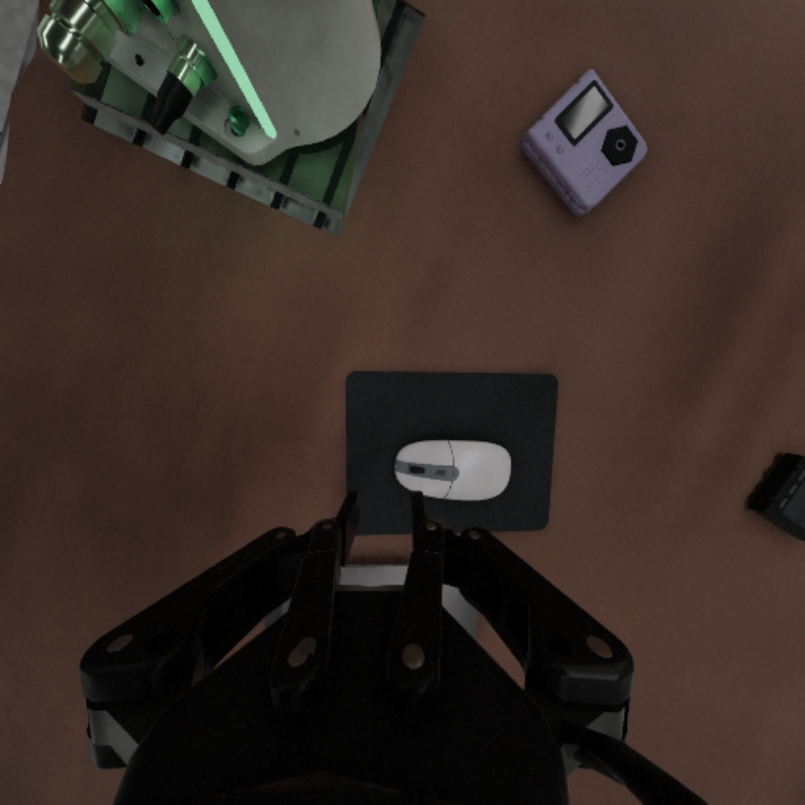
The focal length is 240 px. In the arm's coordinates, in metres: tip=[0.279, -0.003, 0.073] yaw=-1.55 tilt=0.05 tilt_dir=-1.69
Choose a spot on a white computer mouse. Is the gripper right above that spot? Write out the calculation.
White computer mouse: at (474, 470)
Spot straight below the gripper: (385, 462)
Offset right in the image ≈ 0.081 m
Offset up in the image ≈ -0.002 m
Image right, in the arm's axes = (cos(yaw), sin(yaw)) = (cos(-1.55), sin(-1.55)) = (0.021, -1.000)
Image up, in the arm's axes = (-sin(yaw), cos(yaw)) = (1.000, 0.021)
Move = offset right × image right + offset up × image up = 0.081 × (0.021, -1.000) + (-0.002) × (1.000, 0.021) = (0.000, -0.081) m
Target = tip + move = (0.279, -0.003) + (0.000, -0.081) = (0.279, -0.084) m
Length of the move = √(0.000² + (-0.081)²) = 0.081 m
Lined up (within 0.02 m)? 0.081 ≥ 0.02, so no
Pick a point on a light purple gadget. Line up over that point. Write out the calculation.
Light purple gadget: at (596, 156)
Spot straight below the gripper: (385, 462)
Offset right in the image ≈ 0.182 m
Offset up in the image ≈ 0.276 m
Image right, in the arm's axes = (cos(yaw), sin(yaw)) = (cos(-1.55), sin(-1.55)) = (0.021, -1.000)
Image up, in the arm's axes = (-sin(yaw), cos(yaw)) = (1.000, 0.021)
Move = offset right × image right + offset up × image up = 0.182 × (0.021, -1.000) + 0.276 × (1.000, 0.021) = (0.280, -0.176) m
Target = tip + move = (0.279, -0.003) + (0.280, -0.176) = (0.559, -0.179) m
Length of the move = √(0.280² + (-0.176)²) = 0.331 m
Already lined up (within 0.02 m)? 0.331 ≥ 0.02, so no
